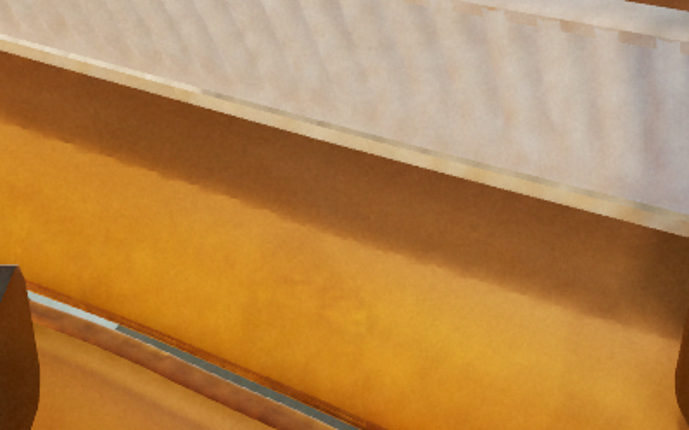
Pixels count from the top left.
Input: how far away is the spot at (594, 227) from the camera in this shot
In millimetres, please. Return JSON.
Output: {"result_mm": 180}
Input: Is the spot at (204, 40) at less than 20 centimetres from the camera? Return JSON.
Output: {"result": true}
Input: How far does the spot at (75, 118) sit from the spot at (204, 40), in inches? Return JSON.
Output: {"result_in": 2.9}
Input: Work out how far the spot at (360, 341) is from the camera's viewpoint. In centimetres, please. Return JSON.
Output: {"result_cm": 17.9}
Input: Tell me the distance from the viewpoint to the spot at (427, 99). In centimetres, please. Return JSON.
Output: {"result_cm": 13.9}
